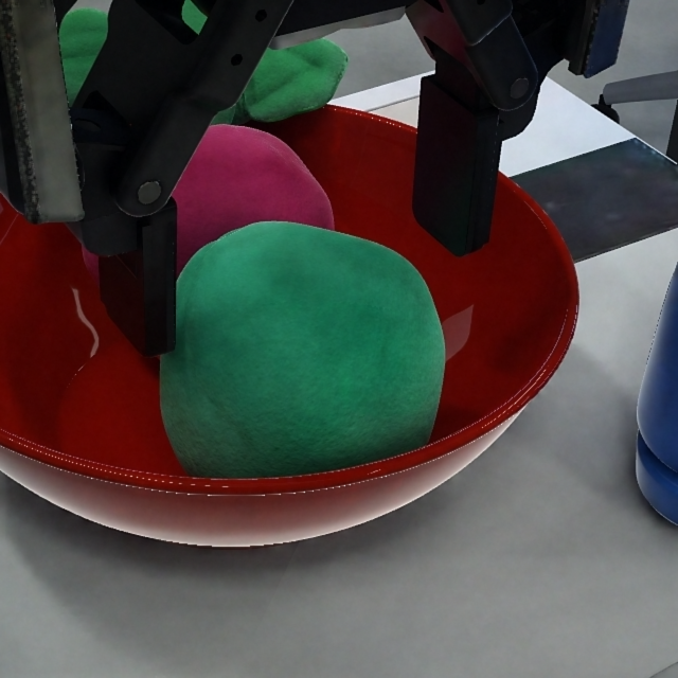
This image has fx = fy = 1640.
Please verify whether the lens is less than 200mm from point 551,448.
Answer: No.
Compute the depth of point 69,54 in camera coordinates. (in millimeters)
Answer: About 426mm from the camera.
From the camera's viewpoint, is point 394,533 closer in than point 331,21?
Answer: No.
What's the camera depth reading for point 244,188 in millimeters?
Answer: Roughly 392mm from the viewpoint.
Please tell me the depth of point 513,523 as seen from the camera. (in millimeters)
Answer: Approximately 388mm.
